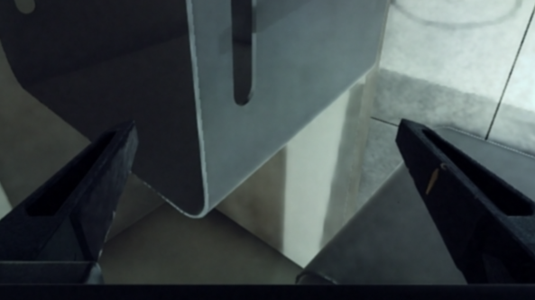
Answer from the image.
In this image, the point at (398, 169) sits on the gripper's right.
Relative to the end effector, the point at (350, 110) falls on the right.
The vertical component of the point at (398, 169)'s offset from the gripper axis, in the wrist image, is 0.16 meters down.
To face the point at (218, 133) head-on, the arm should shift in its camera frame down.
